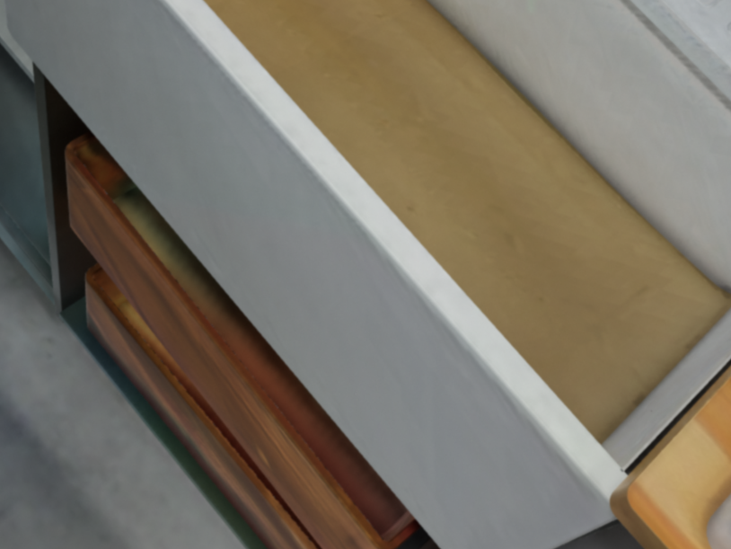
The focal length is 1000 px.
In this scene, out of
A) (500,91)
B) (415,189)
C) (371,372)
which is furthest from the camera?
(500,91)

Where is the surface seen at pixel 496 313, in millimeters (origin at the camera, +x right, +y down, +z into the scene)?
(54, 16, 415)

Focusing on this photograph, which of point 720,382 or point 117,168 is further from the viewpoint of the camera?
point 117,168

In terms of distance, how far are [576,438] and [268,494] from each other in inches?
16.74

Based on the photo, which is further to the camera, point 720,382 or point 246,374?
point 246,374

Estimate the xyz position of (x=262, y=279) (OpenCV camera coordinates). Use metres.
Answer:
(-0.044, 0.002, 0.427)

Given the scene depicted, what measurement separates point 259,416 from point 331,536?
0.286ft

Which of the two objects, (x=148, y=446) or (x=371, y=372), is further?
(x=148, y=446)

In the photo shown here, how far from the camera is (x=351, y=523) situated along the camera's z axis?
0.545 metres

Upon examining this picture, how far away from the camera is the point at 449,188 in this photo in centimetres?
43.9

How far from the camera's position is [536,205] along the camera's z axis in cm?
45.3

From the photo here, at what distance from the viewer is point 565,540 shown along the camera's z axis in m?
0.352

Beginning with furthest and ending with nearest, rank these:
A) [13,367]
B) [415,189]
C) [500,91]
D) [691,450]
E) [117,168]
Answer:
[13,367], [117,168], [500,91], [415,189], [691,450]

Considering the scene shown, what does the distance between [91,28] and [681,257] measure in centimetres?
28.4

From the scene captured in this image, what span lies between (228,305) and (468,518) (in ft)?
1.005

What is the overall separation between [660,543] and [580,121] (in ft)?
0.745

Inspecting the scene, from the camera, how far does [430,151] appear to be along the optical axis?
0.445 m

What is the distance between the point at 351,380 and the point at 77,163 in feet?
0.835

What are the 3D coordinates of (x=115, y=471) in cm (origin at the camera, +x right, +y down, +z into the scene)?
(-20.7, 16.3, 82.6)

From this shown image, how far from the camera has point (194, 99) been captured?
37.7cm

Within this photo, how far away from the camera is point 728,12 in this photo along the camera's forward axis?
15.68 inches

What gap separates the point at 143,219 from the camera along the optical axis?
67.9 centimetres

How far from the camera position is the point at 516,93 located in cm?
48.6
